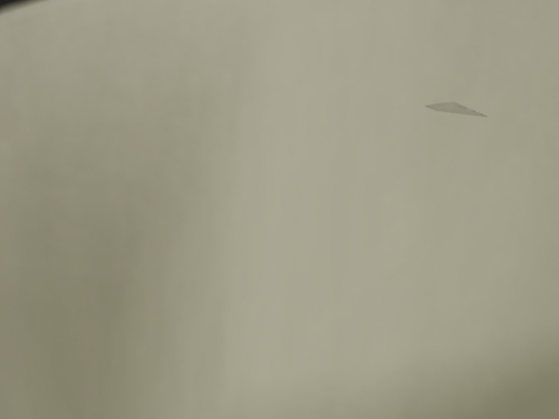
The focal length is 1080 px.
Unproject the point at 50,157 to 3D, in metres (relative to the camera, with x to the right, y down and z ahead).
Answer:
(-0.020, -0.004, 0.093)

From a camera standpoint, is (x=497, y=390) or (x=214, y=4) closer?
(x=214, y=4)

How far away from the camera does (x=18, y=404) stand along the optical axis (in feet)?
0.33

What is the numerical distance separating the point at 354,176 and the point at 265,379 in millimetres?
28

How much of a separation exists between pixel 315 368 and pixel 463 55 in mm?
42

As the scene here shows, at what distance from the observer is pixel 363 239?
0.11 meters

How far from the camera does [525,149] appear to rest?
99 mm

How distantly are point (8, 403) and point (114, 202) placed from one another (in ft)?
0.07

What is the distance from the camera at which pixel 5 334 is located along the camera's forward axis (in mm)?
97

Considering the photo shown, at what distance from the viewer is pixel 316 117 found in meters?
0.10

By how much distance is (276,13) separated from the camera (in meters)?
0.10

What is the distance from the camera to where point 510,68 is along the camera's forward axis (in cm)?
9.6

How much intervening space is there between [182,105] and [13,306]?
2.3 cm

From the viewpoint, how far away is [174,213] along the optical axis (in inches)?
4.11

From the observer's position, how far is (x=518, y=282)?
0.11 m

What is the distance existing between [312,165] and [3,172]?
0.03m

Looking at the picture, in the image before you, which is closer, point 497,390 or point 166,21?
point 166,21

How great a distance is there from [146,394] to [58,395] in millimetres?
12

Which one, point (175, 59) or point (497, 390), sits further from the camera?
point (497, 390)

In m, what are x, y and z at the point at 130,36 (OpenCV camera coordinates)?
(-0.013, -0.015, 0.093)

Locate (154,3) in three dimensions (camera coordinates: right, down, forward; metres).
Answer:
(-0.011, -0.018, 0.092)
